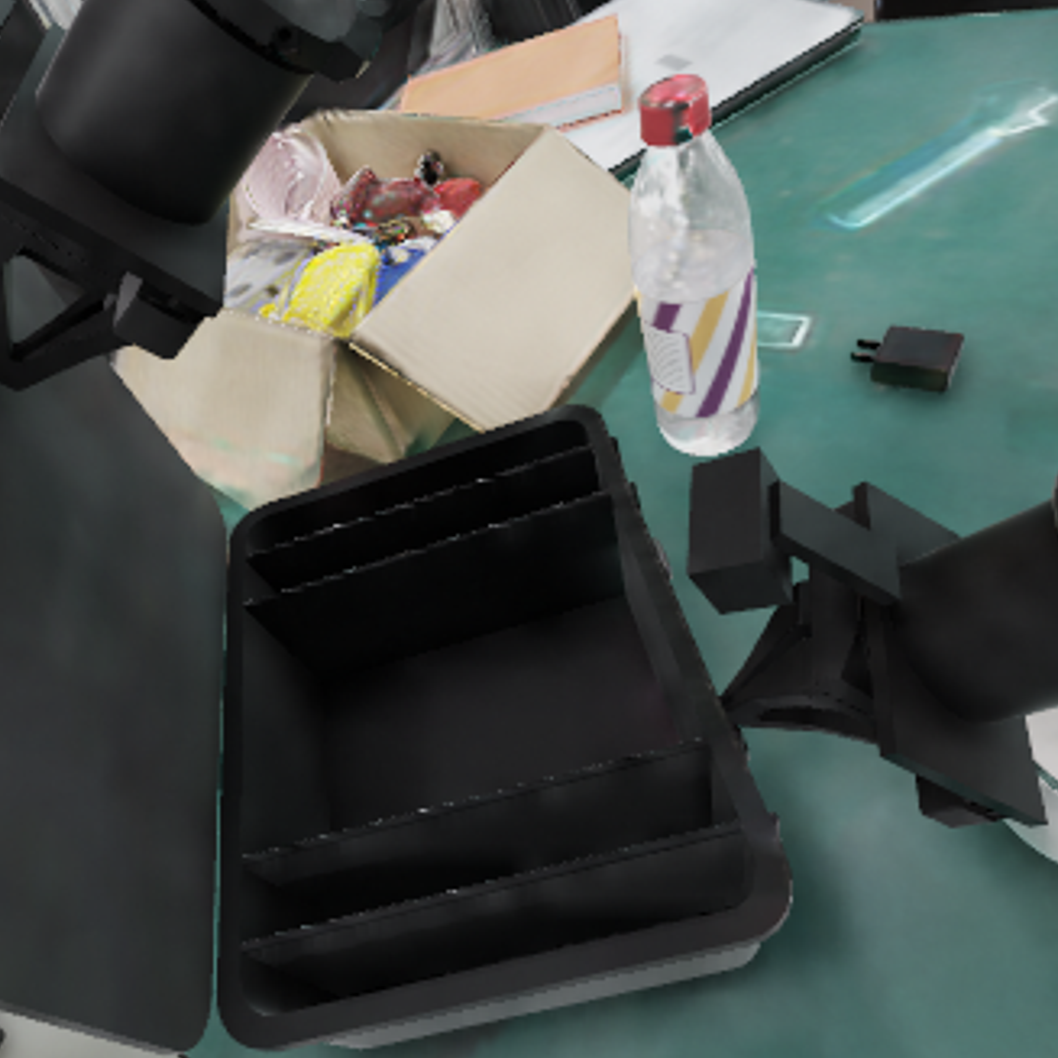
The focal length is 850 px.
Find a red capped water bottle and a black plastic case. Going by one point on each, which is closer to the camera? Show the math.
Red capped water bottle: pixel (690, 208), depth ~ 40.5 cm
Black plastic case: pixel (412, 710), depth ~ 47.2 cm
Compare the depths: 40.5 < 47.2
Closer to the camera: red capped water bottle
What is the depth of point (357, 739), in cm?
47.1
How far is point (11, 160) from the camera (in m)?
0.209
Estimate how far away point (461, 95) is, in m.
0.865
